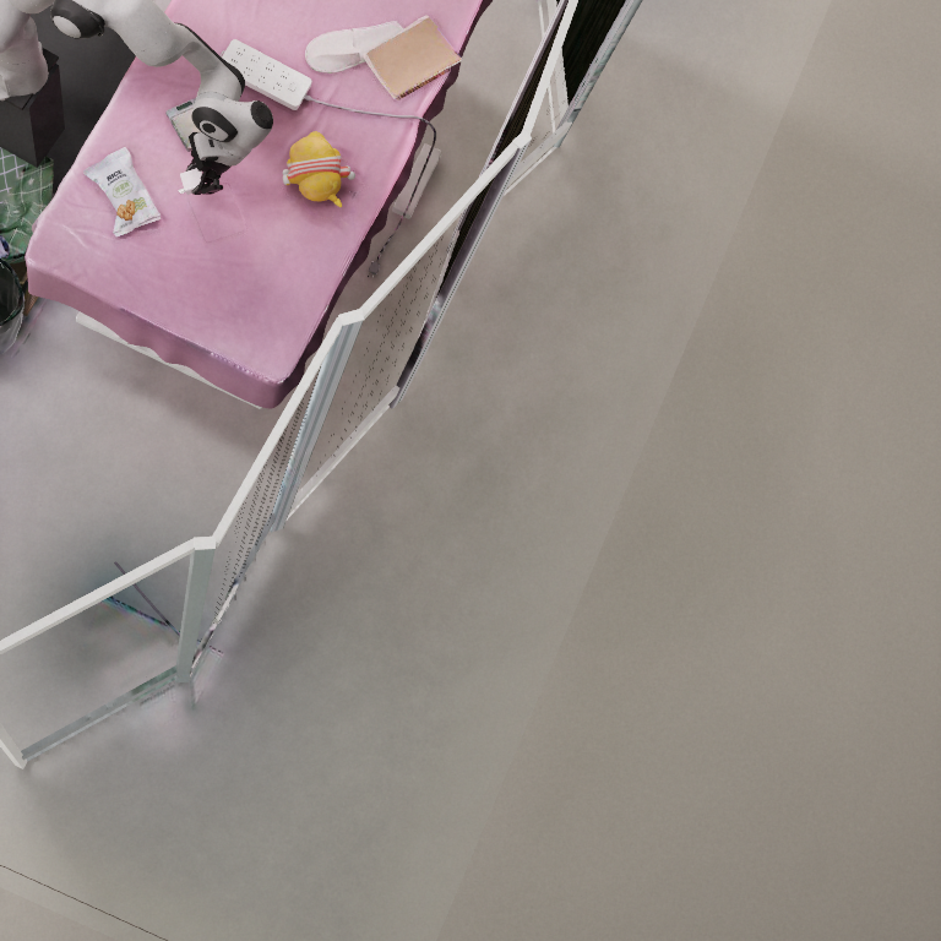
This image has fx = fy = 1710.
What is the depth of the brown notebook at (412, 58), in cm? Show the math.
Real size ≈ 15.5 cm
Edge pixels: (397, 34), (428, 83)
Apparent size = sqrt((428 - 397)^2 + (83 - 34)^2) = 58 px
Distance from the camera = focal length * real size / apparent size = 1710 * 15.5 / 58 = 457.0 cm
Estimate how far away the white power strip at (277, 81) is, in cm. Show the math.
Real size ≈ 25.7 cm
Edge pixels: (221, 52), (312, 99)
Apparent size = sqrt((312 - 221)^2 + (99 - 52)^2) = 102 px
Distance from the camera = focal length * real size / apparent size = 1710 * 25.7 / 102 = 430.9 cm
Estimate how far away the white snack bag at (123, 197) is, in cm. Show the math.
Real size ≈ 19.7 cm
Edge pixels: (104, 158), (138, 226)
Apparent size = sqrt((138 - 104)^2 + (226 - 158)^2) = 76 px
Distance from the camera = focal length * real size / apparent size = 1710 * 19.7 / 76 = 443.2 cm
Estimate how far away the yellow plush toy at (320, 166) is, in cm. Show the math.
Real size ≈ 14.8 cm
Edge pixels: (306, 198), (330, 145)
Apparent size = sqrt((330 - 306)^2 + (198 - 145)^2) = 58 px
Distance from the camera = focal length * real size / apparent size = 1710 * 14.8 / 58 = 436.3 cm
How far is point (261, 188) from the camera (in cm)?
433.3
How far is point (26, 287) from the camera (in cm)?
468.4
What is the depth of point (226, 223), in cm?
429.2
